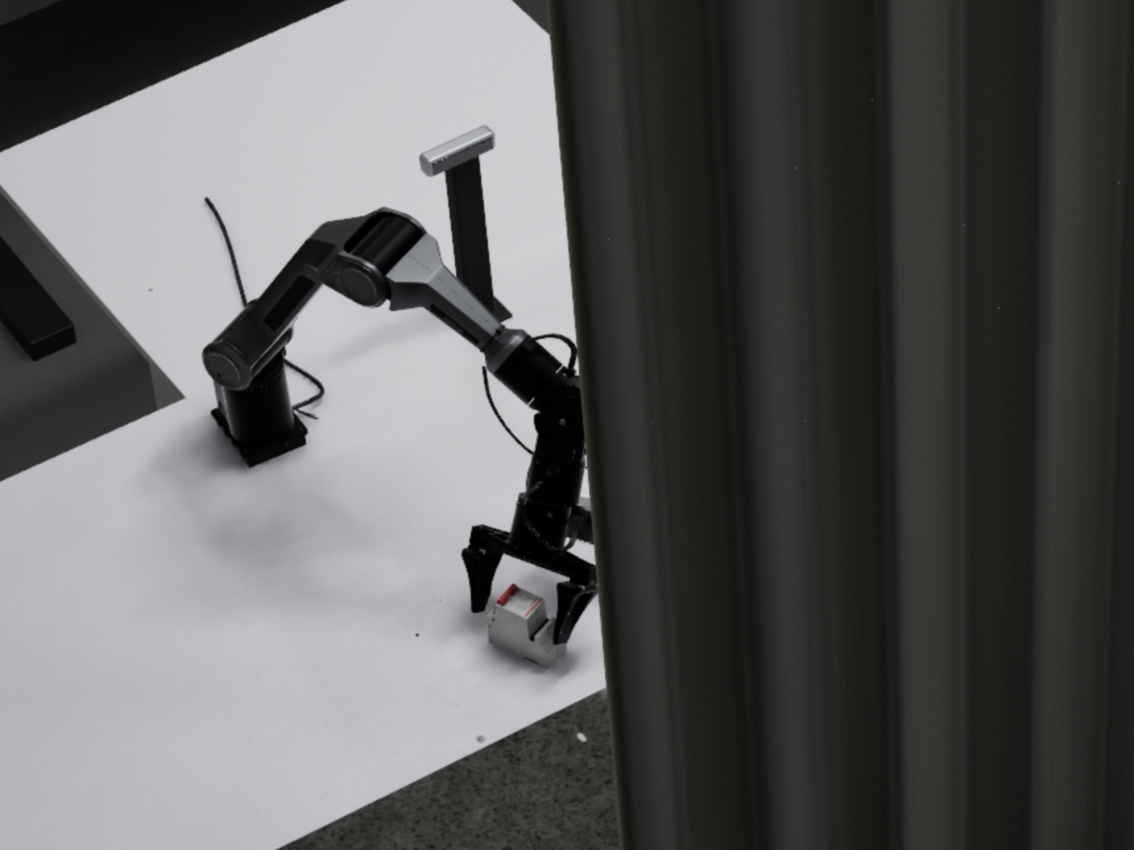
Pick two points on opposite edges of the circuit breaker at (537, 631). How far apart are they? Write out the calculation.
Actual span ≈ 8.8 cm
Opposite edges: (493, 608), (566, 647)
Apparent span = sqrt((566 - 493)^2 + (647 - 608)^2) = 83 px
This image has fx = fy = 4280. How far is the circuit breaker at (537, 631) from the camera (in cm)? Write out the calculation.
Distance = focal length * actual span / apparent span = 4280 * 8.8 / 83 = 453.8 cm
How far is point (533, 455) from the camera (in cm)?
447.8
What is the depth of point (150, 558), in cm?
468.1
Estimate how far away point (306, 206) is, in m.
5.085
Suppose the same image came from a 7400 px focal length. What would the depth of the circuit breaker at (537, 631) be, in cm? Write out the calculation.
Distance = focal length * actual span / apparent span = 7400 * 8.8 / 83 = 784.6 cm
